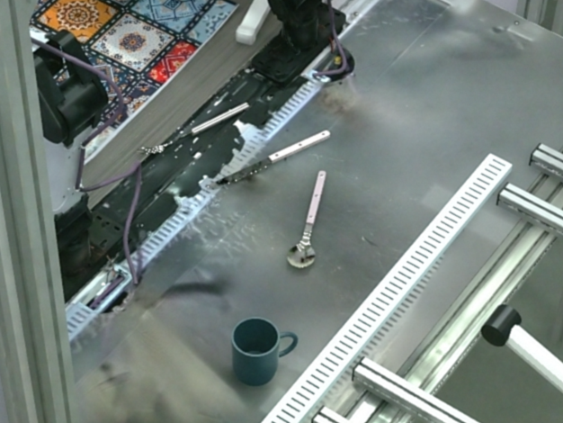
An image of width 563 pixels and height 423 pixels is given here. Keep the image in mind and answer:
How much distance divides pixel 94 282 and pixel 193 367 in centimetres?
22.5

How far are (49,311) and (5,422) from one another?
0.405m

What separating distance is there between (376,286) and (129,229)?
15.33 inches

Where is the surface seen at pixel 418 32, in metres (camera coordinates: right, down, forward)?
(0.241, -0.314, 2.917)

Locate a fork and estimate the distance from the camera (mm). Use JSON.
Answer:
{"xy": [221, 118], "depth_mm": 2760}

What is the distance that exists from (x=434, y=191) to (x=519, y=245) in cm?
16.6

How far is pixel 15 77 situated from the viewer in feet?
5.302

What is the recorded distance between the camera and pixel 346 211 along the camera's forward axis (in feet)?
8.689

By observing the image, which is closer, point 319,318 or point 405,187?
point 319,318

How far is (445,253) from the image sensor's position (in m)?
2.597

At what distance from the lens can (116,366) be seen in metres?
2.443

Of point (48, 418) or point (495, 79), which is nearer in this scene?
point (48, 418)

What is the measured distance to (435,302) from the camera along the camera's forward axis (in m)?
2.534

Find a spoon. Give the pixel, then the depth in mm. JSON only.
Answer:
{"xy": [306, 256], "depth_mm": 2581}

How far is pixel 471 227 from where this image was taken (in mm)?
2633

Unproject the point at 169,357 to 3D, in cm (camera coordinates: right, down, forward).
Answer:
(-16.6, 21.7, 245.6)

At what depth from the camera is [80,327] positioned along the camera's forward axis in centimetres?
248.8

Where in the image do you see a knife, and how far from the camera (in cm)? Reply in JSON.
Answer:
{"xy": [258, 167], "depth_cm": 269.6}

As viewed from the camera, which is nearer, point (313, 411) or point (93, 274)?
point (313, 411)

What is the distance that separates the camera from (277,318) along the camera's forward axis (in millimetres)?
2508
